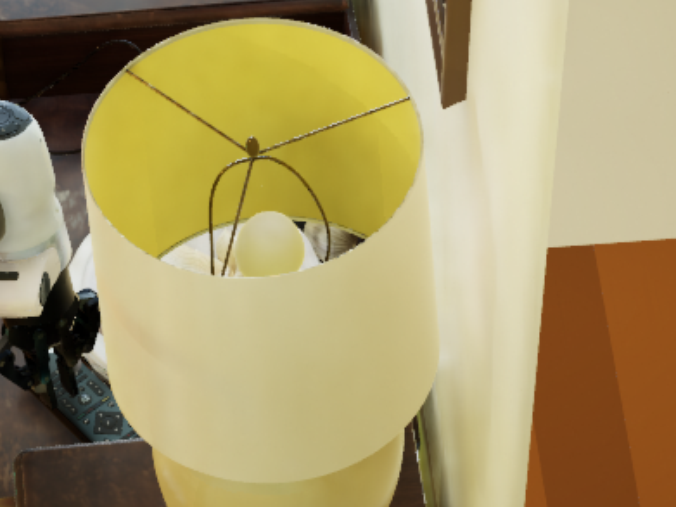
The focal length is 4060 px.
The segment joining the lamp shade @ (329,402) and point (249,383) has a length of 8 cm.
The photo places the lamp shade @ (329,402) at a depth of 338 cm.
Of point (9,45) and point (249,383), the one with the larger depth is point (9,45).
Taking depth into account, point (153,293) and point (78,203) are 89 cm apart.
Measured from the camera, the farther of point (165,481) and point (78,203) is point (78,203).
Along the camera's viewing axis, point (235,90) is 349 cm out.
